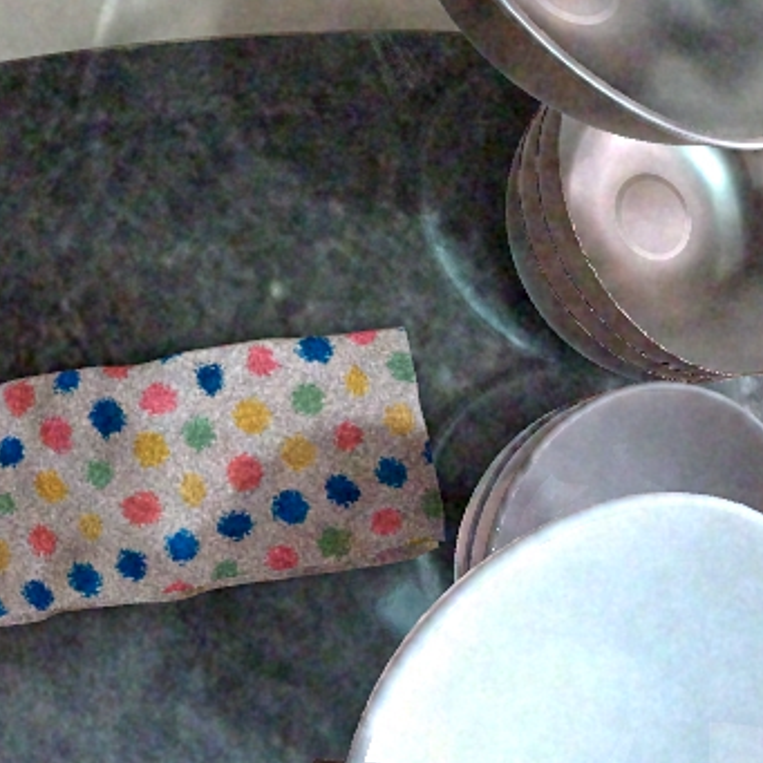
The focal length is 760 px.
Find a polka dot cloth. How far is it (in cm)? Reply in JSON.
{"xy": [323, 439], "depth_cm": 31.2}
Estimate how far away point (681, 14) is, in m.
0.219
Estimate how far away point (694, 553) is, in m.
0.181
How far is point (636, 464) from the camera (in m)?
0.307
